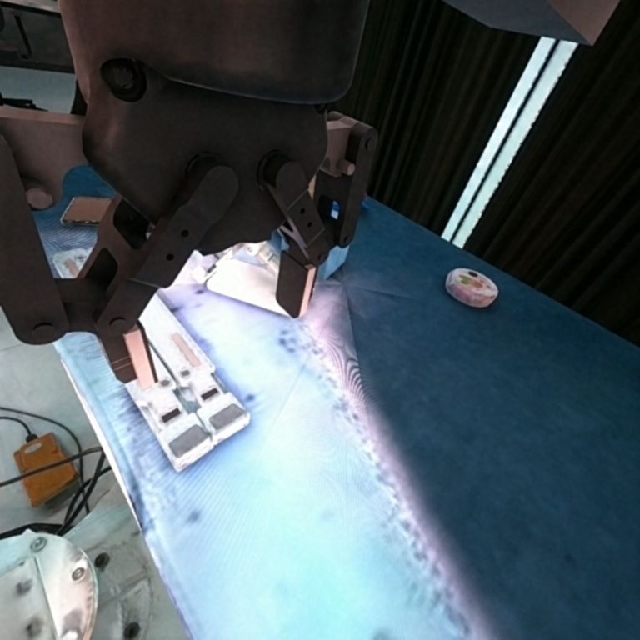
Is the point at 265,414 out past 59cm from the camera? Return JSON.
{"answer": false}
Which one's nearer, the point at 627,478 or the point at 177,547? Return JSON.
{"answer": "point at 177,547"}
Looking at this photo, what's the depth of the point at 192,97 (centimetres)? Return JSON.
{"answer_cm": 8.0}
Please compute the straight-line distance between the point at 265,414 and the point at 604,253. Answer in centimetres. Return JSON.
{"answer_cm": 84.7}
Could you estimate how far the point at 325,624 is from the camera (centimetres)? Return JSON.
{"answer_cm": 17.0}
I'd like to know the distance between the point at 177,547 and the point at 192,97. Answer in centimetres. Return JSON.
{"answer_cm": 22.2}
